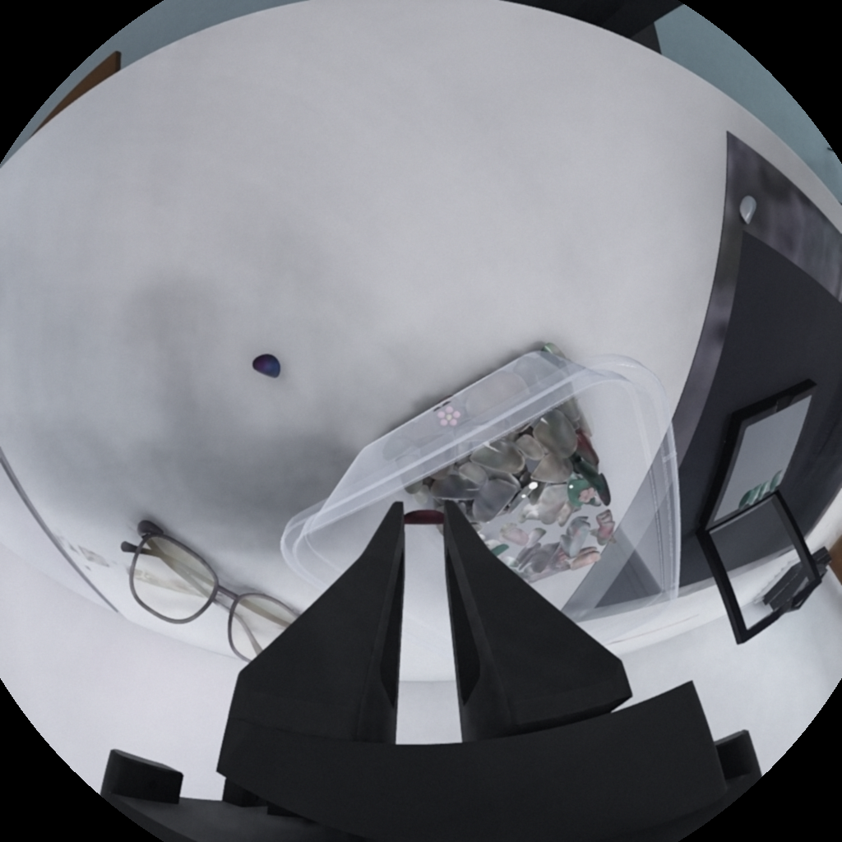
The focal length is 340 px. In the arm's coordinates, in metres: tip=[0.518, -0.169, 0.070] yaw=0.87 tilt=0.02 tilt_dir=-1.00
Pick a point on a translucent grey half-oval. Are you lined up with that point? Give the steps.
Translucent grey half-oval: at (485, 501)
Going straight down, the gripper lands at: (422, 470)
Gap right in the picture ≈ 0.025 m
Gap up in the picture ≈ -0.014 m
Picture right, in the arm's axes = (cos(yaw), sin(yaw)) = (cos(0.87), sin(0.87)) = (0.645, 0.764)
Picture up, in the arm's axes = (-sin(yaw), cos(yaw)) = (-0.764, 0.645)
Move = gap right * picture right + gap up * picture up = 0.025 * (0.645, 0.764) + (-0.014) * (-0.764, 0.645) = (0.027, 0.010) m
New position = tip + move = (0.518, -0.169) + (0.027, 0.010) = (0.545, -0.159) m
Length of the move = sqrt(0.027^2 + 0.010^2) = 0.029 m
Lined up (within 0.02 m)? 0.029 >= 0.02, so no
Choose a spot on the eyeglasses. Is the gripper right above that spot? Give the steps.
Eyeglasses: at (249, 630)
Going straight down, the gripper lands at: (422, 470)
Gap right in the picture ≈ -0.117 m
Gap up in the picture ≈ -0.127 m
Picture right, in the arm's axes = (cos(yaw), sin(yaw)) = (cos(0.87), sin(0.87)) = (0.645, 0.764)
Picture up, in the arm's axes = (-sin(yaw), cos(yaw)) = (-0.764, 0.645)
Move = gap right * picture right + gap up * picture up = -0.117 * (0.645, 0.764) + (-0.127) * (-0.764, 0.645) = (0.022, -0.171) m
New position = tip + move = (0.518, -0.169) + (0.022, -0.171) = (0.540, -0.340) m
Length of the move = sqrt(0.022^2 + (-0.171)^2) = 0.172 m
Lined up (within 0.02 m)? 0.172 >= 0.02, so no
